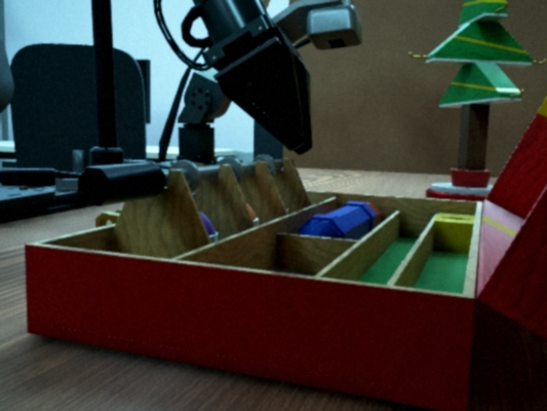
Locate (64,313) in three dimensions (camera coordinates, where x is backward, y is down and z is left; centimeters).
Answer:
(-23.6, 4.6, 8.8)

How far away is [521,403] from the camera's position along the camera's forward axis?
19.5 cm

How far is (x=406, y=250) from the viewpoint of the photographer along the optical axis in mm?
416

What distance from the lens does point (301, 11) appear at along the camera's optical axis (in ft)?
1.547

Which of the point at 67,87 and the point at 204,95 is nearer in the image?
the point at 204,95

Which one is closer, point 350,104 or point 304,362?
point 304,362

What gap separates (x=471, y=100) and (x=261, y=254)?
0.467m

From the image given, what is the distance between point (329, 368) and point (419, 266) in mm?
152

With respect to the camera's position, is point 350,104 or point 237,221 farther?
point 350,104

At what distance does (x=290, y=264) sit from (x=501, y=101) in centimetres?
40.9

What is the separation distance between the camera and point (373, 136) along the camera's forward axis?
1443 millimetres

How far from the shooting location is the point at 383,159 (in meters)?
1.441

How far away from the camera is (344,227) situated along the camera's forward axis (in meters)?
0.361

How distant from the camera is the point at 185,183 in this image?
27.1 centimetres

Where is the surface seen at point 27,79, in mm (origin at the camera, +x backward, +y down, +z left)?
(-1937, -433, 848)

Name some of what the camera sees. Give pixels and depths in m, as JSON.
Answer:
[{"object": "trunk", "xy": [477, 137], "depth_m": 0.696}, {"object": "big tree tier", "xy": [476, 78], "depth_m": 0.672}]

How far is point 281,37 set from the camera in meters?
0.462

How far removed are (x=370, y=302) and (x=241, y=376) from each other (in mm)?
60
